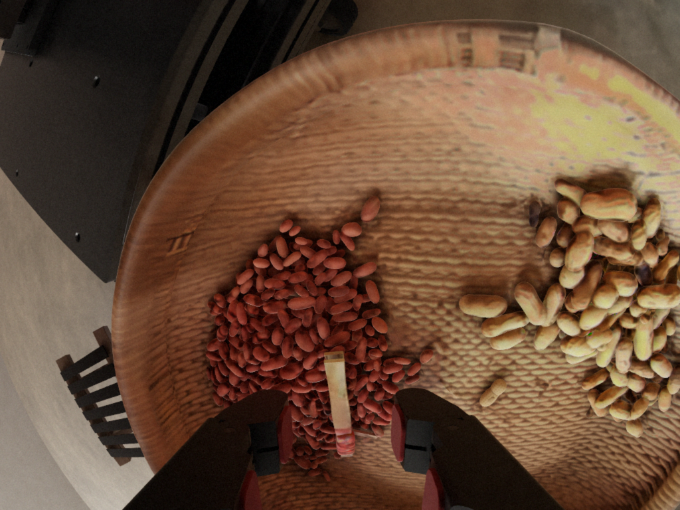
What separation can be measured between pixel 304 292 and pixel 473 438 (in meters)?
0.155

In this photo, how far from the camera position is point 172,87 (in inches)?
8.00

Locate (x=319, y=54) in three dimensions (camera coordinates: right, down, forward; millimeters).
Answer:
(-9, -90, 126)

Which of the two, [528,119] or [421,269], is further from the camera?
[421,269]

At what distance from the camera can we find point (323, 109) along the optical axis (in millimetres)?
166

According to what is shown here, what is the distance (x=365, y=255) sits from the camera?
0.808ft

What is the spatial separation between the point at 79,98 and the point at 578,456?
620 mm

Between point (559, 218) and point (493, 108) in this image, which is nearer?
point (493, 108)

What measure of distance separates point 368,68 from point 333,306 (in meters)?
0.166

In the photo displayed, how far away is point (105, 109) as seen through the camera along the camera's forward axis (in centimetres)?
20.6

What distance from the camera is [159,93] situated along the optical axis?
0.194 metres

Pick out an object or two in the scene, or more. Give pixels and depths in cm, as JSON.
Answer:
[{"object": "wooden stool", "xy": [71, 374], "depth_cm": 51.5}]

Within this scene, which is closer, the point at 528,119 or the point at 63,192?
the point at 528,119

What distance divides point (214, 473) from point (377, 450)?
220 millimetres

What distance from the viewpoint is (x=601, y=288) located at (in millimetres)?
171

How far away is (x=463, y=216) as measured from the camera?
8.77 inches

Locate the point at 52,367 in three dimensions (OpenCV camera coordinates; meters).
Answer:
(-1.341, 0.526, 1.022)

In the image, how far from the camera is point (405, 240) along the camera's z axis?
236 mm
